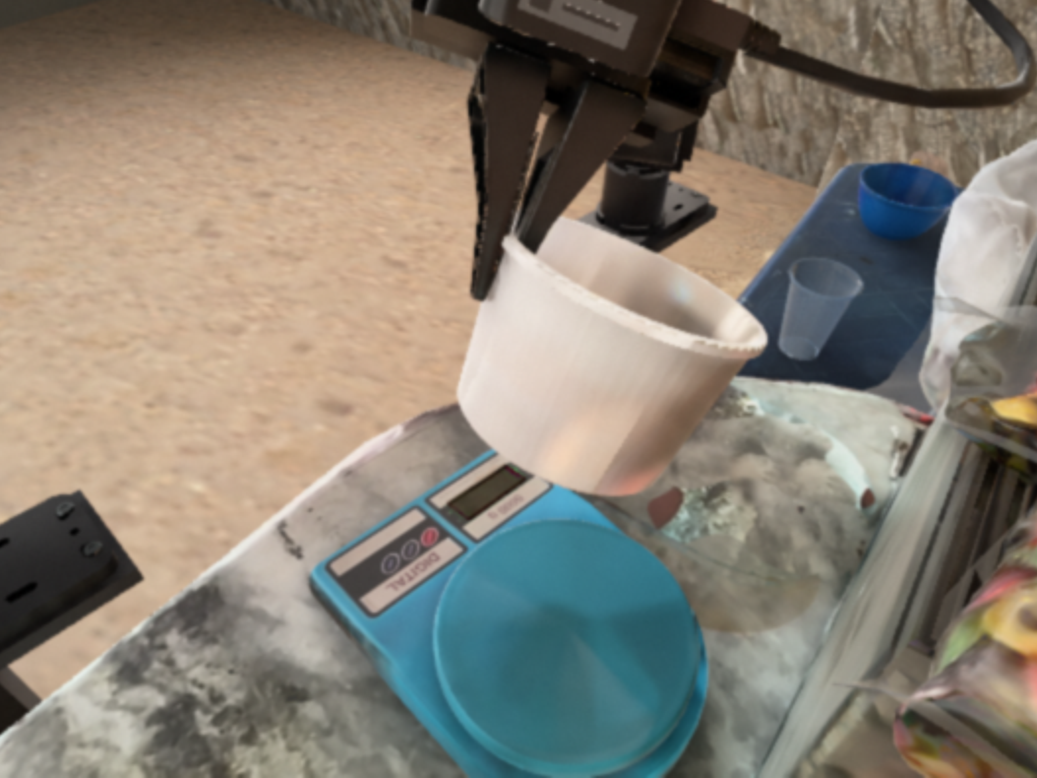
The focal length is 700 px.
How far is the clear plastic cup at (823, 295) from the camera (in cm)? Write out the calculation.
Actual size ≈ 10.3 cm
Edge pixels: (814, 358), (829, 260)
Apparent size = √((829 - 814)² + (358 - 260)²) = 99 px
Depth = focal length · actual size / apparent size = 700 · 10.3 / 99 = 72.8 cm
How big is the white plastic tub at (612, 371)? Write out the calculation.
Actual size ≈ 8.8 cm
Edge pixels: (480, 306), (702, 417)
Apparent size = √((702 - 480)² + (417 - 306)²) = 248 px
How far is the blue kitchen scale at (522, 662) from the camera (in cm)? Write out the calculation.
Actual size ≈ 14.2 cm
Edge pixels: (424, 726), (640, 543)
Apparent size = √((640 - 424)² + (726 - 543)²) = 283 px
Depth = focal length · actual size / apparent size = 700 · 14.2 / 283 = 35.1 cm
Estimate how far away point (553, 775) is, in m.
0.302
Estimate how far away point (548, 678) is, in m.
0.325
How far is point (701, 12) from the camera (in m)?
0.162
